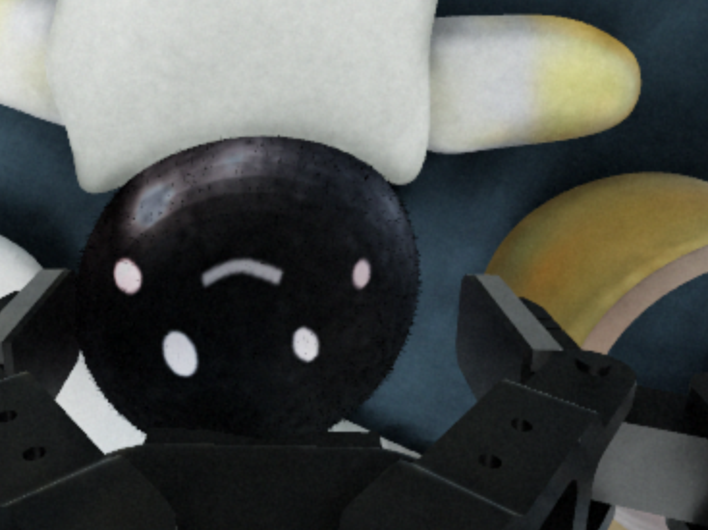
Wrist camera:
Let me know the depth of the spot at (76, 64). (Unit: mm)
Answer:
It's 128 mm away.
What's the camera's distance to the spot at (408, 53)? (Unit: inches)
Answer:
That's 5.5 in.
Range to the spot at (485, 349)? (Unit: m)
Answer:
About 0.137 m.
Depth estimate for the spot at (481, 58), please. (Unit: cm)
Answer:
Roughly 15.6 cm.
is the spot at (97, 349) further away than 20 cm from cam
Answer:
no
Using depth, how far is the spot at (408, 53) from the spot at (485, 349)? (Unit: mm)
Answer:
Estimated: 62 mm.
